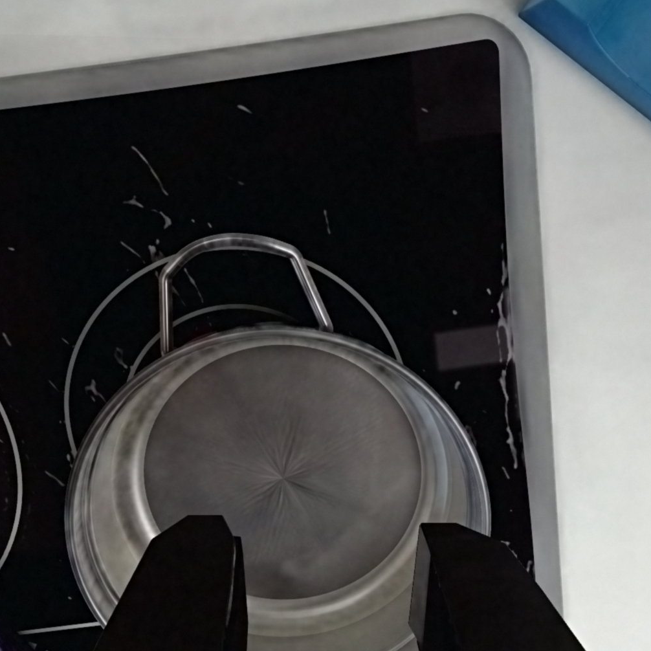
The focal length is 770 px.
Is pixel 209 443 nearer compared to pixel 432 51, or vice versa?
pixel 432 51

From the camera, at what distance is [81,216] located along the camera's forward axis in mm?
188

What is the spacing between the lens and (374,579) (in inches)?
8.37

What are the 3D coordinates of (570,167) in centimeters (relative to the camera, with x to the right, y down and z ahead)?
(6.1, -3.9, 19.2)

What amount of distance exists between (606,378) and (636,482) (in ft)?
0.11

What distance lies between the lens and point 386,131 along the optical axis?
185 mm

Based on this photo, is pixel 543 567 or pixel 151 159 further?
pixel 543 567

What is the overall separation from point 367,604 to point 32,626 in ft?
0.32

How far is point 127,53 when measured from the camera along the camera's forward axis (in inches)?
7.21

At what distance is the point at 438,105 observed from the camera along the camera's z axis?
183mm

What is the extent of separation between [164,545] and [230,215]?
10.0cm

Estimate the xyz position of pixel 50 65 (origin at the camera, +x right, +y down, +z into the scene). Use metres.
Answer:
(-0.066, -0.062, 0.183)

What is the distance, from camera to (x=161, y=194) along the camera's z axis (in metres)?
0.19

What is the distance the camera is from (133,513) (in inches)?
8.08

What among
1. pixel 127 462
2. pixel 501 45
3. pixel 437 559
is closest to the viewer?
pixel 437 559

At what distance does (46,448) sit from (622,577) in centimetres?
16.6

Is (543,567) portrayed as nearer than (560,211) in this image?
No

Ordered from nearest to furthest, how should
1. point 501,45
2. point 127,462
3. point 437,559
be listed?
point 437,559 < point 501,45 < point 127,462

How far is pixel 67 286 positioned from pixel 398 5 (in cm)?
10.5

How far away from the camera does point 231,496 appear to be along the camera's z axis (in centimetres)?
20.6

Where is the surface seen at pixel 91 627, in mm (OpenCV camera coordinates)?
(-67, 86, 217)

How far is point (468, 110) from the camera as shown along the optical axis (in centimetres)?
18.4

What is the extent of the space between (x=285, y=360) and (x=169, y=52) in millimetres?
80
